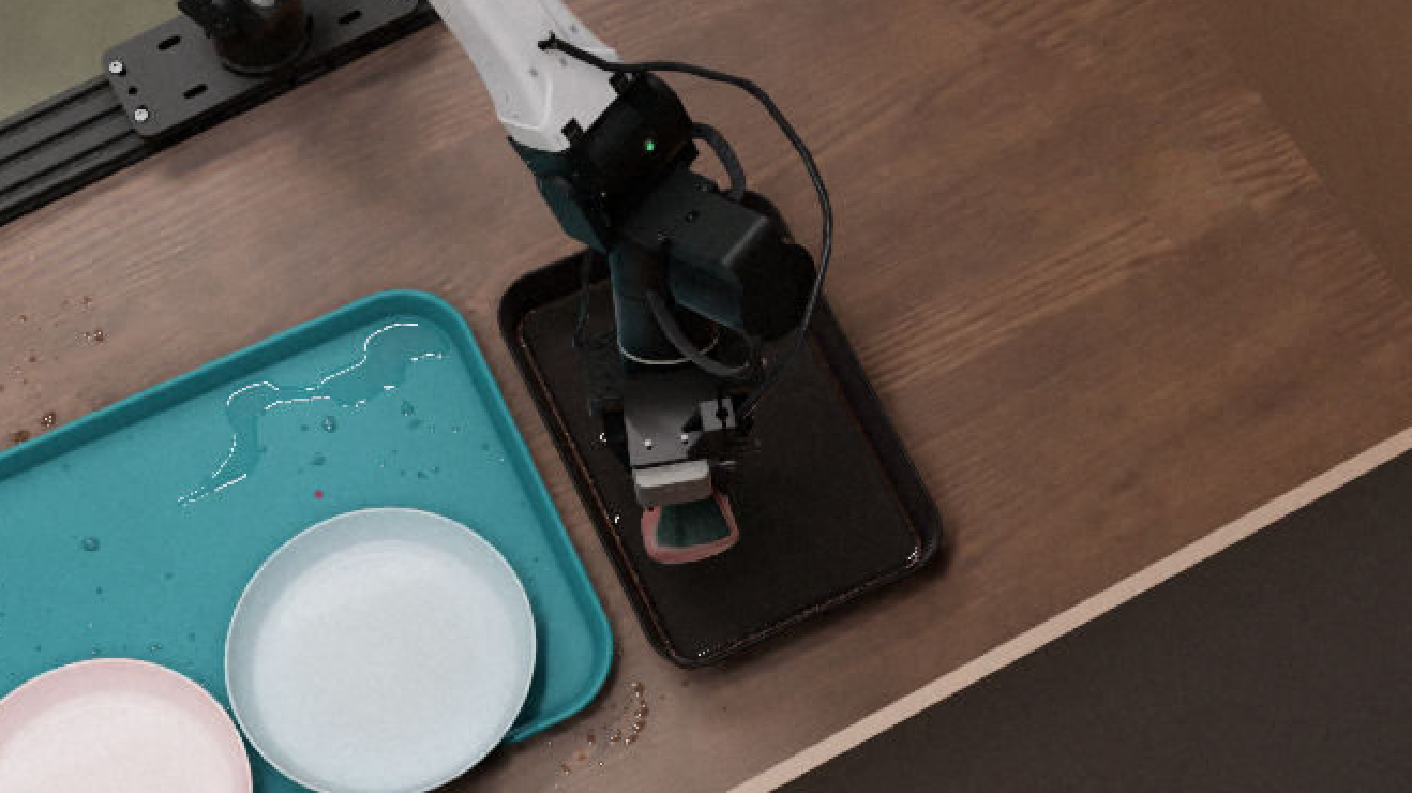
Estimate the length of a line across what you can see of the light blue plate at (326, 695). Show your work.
Physical size ≈ 18.4 cm
Edges: (224, 650), (535, 650)
Apparent size = 535 − 224 = 311 px
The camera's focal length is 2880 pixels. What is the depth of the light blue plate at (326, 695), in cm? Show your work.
Depth = focal length × physical size ÷ apparent size = 2880 × 18.4 ÷ 311 = 170.4 cm
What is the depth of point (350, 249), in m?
1.82
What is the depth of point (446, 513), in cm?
174.9
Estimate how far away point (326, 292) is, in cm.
181.4
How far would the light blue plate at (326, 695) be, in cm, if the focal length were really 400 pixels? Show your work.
Depth = focal length × physical size ÷ apparent size = 400 × 18.4 ÷ 311 = 23.7 cm
